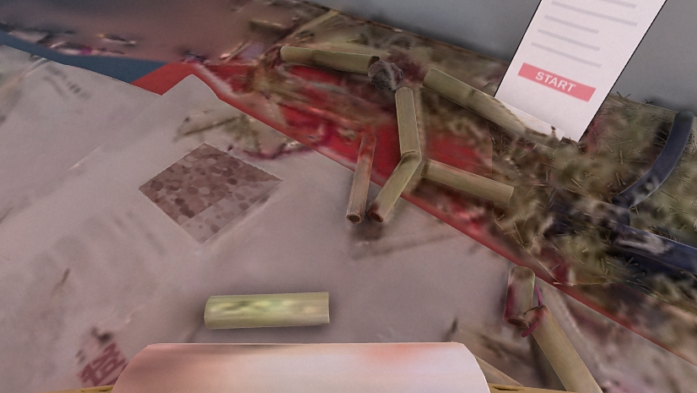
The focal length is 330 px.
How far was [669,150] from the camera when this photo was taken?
0.25 metres

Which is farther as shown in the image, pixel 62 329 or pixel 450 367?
pixel 62 329

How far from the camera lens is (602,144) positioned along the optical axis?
271 millimetres

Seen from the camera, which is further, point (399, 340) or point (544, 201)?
point (544, 201)

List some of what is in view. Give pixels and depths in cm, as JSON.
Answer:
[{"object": "reed tubes", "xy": [523, 289], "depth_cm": 19.3}, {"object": "green reed tube", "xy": [272, 314], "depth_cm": 17.9}]

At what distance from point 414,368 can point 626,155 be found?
294 millimetres

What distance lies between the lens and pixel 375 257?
217 mm

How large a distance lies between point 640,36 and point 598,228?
14.2 cm

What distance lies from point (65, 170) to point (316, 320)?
23.7cm

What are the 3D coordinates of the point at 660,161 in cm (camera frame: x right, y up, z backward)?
(22.1, 2.5, -24.7)

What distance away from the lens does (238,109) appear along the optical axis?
30.0 centimetres

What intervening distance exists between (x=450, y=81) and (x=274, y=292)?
21.8 cm

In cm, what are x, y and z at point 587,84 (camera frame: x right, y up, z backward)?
(18.2, 8.5, -26.4)

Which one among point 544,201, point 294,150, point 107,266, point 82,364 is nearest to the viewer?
point 82,364

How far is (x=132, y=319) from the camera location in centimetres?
19.2

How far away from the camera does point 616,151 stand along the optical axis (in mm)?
267

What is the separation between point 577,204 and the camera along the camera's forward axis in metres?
0.23

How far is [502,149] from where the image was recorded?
274 millimetres
